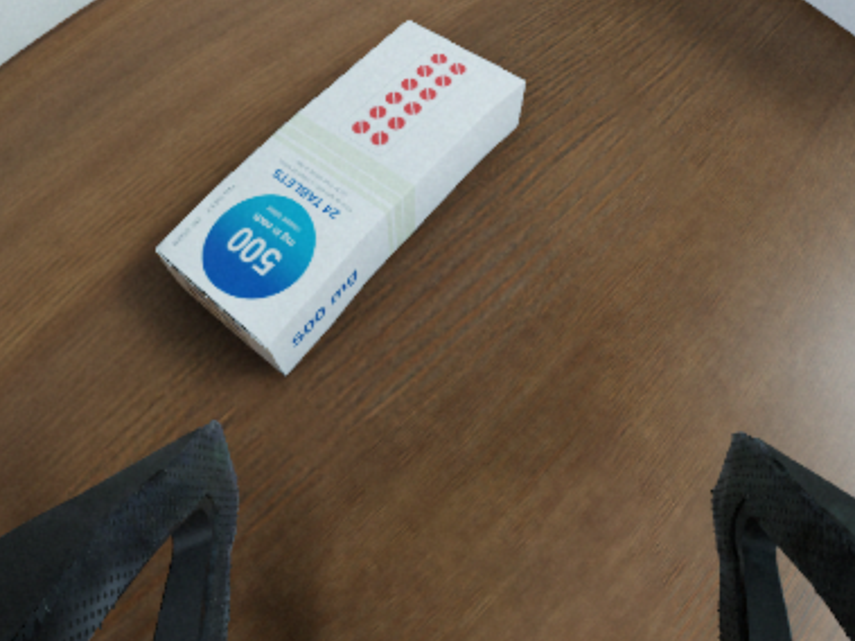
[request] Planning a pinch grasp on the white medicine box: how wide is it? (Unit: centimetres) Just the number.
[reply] 5.4
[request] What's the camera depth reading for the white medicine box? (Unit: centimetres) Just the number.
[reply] 17.9
